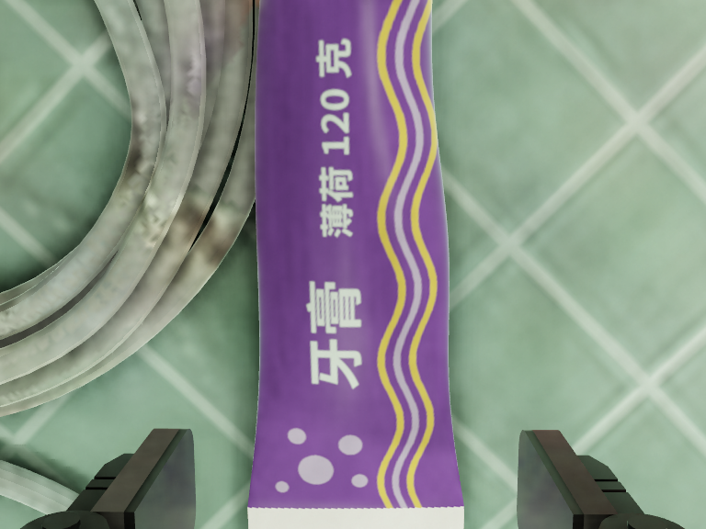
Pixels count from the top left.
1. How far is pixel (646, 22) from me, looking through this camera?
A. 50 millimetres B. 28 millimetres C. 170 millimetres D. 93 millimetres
C
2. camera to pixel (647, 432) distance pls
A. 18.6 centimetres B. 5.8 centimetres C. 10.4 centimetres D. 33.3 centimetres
A
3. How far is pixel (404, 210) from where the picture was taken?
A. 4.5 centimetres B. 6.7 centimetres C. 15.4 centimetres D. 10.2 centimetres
C
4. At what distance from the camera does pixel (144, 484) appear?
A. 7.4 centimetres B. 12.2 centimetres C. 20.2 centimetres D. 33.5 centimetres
B
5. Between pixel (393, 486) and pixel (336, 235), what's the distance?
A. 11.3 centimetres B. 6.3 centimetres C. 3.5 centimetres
B
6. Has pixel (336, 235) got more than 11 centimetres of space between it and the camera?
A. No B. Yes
B
